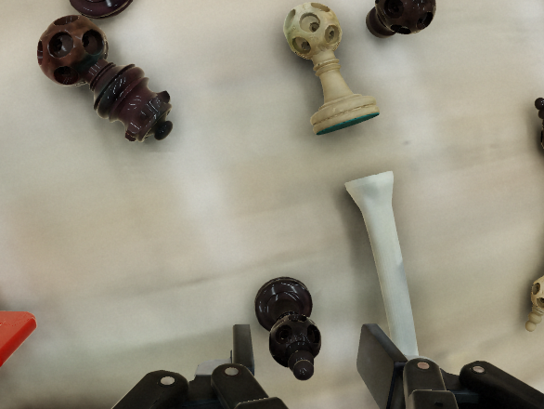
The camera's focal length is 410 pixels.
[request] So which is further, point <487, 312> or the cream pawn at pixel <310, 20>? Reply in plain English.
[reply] In this photo, of point <487, 312> and the cream pawn at pixel <310, 20>, the more distant one is point <487, 312>.
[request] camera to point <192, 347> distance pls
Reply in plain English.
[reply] The depth of point <192, 347> is 19.7 centimeters.
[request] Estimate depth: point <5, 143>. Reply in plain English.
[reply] The camera is separated from point <5, 143> by 17.3 centimeters.
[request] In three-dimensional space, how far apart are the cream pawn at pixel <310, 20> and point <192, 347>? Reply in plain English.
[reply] The Euclidean distance from the cream pawn at pixel <310, 20> to point <192, 347> measures 16.4 centimeters.
